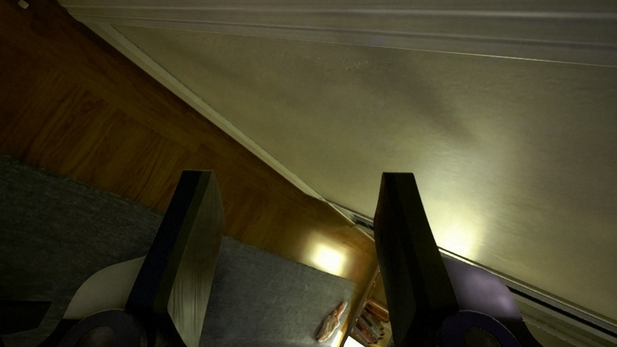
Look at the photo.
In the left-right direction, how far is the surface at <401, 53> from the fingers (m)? It comes to 0.109 m right.
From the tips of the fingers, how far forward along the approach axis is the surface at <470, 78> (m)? About 0.277 m along the axis.
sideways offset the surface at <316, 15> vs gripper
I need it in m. Maybe 0.011 m right.
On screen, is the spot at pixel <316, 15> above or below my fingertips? The spot at pixel <316, 15> appears above the fingertips in the photo.
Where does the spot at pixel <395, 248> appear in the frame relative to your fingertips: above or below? The spot at pixel <395, 248> appears below the fingertips in the frame.
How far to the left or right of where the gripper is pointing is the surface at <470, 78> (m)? Looks like 0.179 m right.
